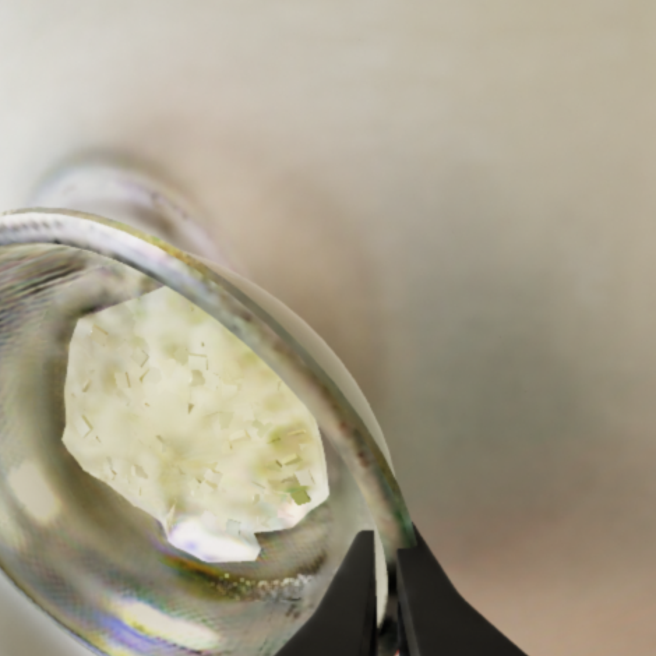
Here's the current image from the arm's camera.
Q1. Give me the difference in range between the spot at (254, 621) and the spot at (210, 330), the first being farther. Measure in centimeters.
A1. Approximately 3.2 centimeters

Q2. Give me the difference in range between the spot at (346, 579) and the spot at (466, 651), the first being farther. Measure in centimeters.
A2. Approximately 2.8 centimeters

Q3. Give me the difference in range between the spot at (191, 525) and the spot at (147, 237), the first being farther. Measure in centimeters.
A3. Approximately 6.3 centimeters

